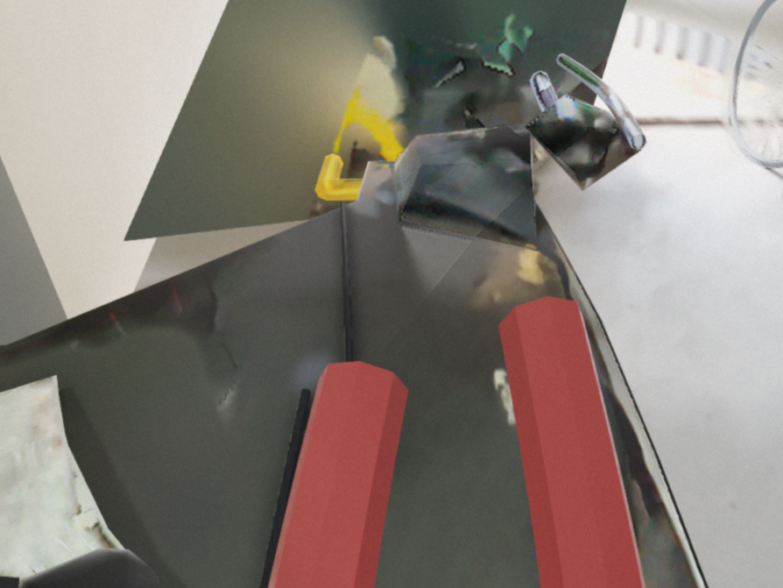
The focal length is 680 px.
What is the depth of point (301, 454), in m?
0.10
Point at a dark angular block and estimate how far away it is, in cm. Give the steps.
Pixel: (441, 173)
Endpoints: (419, 225), (626, 107)
Size in the image = sqrt((626 - 419)^2 + (225 - 107)^2) = 238 px
Actual size ≈ 15.9 cm
Distance = focal length * actual size / size in the image = 680 * 15.9 / 238 = 45.4 cm
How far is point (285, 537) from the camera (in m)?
0.09
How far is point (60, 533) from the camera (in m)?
0.24
